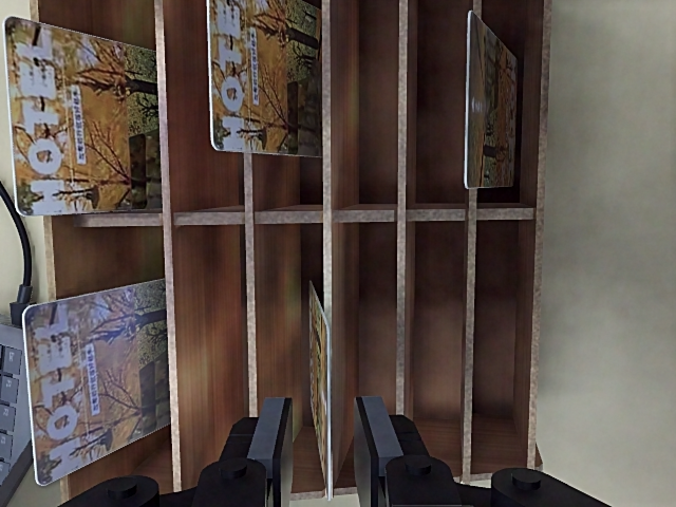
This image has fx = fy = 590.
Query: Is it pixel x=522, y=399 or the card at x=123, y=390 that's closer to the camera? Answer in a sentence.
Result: That's the card at x=123, y=390.
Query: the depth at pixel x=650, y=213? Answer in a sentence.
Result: It's about 28.1 centimetres away.
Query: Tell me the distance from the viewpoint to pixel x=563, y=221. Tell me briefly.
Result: 28.8 centimetres.
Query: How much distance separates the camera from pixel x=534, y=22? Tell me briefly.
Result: About 22.4 centimetres.
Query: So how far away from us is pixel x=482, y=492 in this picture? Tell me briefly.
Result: Close to 11.1 centimetres.
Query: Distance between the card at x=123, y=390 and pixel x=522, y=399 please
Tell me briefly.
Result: Straight line: 15.3 centimetres.
